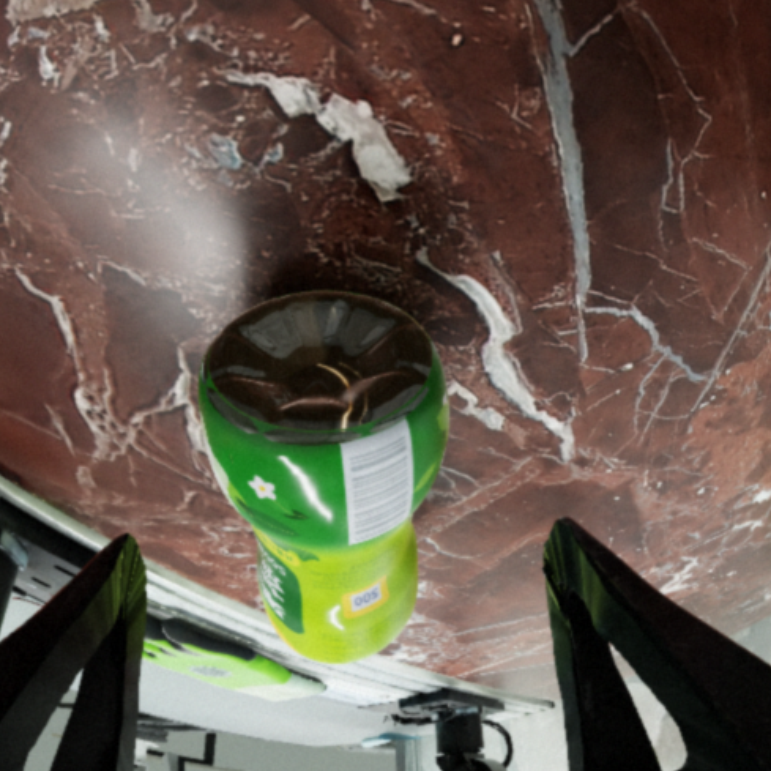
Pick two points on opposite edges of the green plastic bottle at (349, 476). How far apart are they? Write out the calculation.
Physical size: about 5.4 cm
Edges: (216, 476), (436, 476)
Apparent size = 436 - 216 = 220 px
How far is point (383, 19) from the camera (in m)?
0.096
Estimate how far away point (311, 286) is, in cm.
14.8
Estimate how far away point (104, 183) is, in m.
0.123
